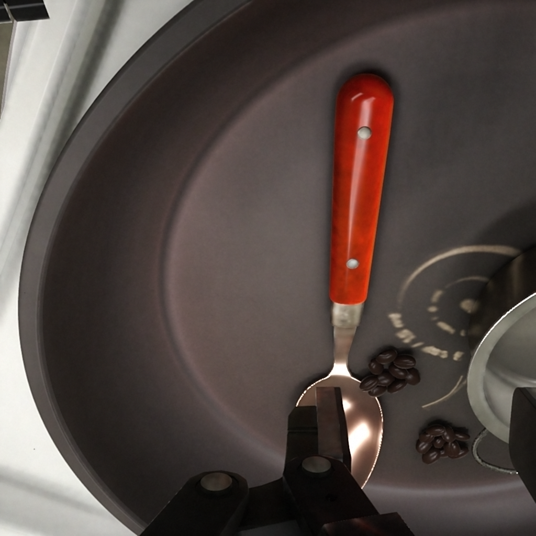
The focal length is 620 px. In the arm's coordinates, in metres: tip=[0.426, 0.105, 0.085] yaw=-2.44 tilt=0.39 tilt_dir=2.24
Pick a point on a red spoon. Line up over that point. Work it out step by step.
Red spoon: pixel (365, 143)
Going straight down, the gripper lands at: (388, 241)
Offset right in the picture ≈ -0.011 m
Offset up in the picture ≈ 0.044 m
Picture right, in the arm's axes = (cos(yaw), sin(yaw)) = (cos(-2.44), sin(-2.44)) = (-0.764, -0.645)
Picture up, in the arm's axes = (-sin(yaw), cos(yaw)) = (0.645, -0.764)
Move = offset right × picture right + offset up × picture up = -0.011 × (-0.764, -0.645) + 0.044 × (0.645, -0.764) = (0.037, -0.027) m
Goal = tip + move = (0.426, 0.105) + (0.037, -0.027) = (0.463, 0.078) m
Distance to move = √(0.037² + (-0.027)²) = 0.046 m
Lined up already (within 0.02 m)? 0.046 ≥ 0.02, so no
